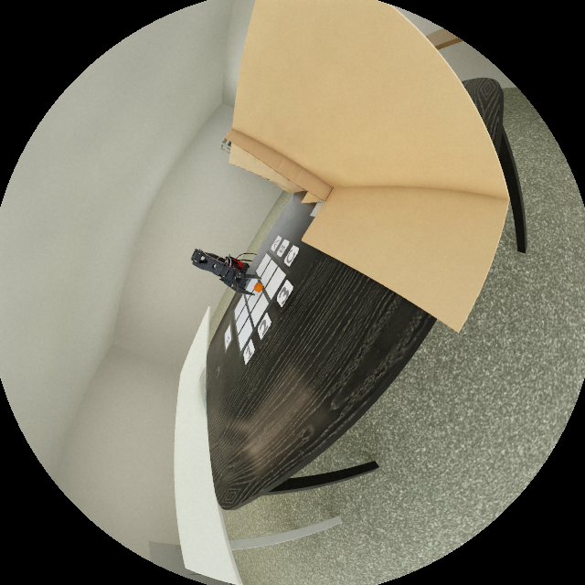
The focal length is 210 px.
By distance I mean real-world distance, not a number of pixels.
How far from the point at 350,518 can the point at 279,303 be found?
1.180 meters

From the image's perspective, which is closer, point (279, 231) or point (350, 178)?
point (350, 178)

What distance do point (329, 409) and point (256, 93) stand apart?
548 mm

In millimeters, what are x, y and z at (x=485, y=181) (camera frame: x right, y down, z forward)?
(241, -139, 155)

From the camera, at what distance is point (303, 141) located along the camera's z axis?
1.245ft

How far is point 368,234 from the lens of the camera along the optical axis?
360mm

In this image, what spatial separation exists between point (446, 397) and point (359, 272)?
2.478ft

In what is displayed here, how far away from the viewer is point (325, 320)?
0.372 metres

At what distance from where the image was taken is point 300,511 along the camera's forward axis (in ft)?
2.673

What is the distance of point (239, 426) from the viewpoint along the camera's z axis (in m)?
0.460

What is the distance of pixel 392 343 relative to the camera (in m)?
0.241

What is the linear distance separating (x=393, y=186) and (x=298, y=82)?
262mm

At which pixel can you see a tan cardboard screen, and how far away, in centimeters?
(366, 119), 21.0 centimeters

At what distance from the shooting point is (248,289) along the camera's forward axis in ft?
2.800

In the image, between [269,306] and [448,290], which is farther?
[269,306]

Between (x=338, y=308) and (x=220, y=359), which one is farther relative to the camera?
(x=220, y=359)

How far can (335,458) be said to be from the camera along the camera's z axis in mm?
900

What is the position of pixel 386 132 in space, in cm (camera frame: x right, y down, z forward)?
(13.1, -22.4, 21.2)
